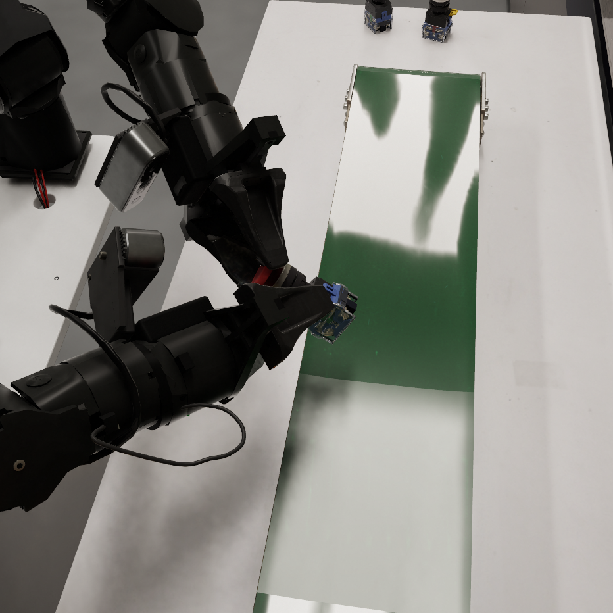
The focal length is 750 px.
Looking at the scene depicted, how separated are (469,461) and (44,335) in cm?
43.1

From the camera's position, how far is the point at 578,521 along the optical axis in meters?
0.608

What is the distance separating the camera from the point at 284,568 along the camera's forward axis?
52.4 centimetres

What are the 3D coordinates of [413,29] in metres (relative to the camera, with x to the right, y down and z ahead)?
(0.151, -0.390, 1.051)

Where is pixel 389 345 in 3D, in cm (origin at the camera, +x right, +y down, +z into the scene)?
(7.1, 3.3, 63.8)

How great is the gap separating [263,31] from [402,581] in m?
0.804

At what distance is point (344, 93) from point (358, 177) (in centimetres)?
24.5

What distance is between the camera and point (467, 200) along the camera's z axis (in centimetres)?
74.1

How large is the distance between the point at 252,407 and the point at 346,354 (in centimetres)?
10.9

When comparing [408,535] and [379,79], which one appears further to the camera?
[379,79]

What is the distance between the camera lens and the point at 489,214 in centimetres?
82.4

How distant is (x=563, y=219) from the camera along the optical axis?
2.674 ft

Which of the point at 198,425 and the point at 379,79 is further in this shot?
the point at 379,79

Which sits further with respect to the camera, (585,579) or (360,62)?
(360,62)

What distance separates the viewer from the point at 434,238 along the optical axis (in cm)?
71.3

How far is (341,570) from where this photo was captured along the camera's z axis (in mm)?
522

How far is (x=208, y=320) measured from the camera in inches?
19.15

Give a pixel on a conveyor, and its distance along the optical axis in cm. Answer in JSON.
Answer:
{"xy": [483, 75], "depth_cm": 86.1}
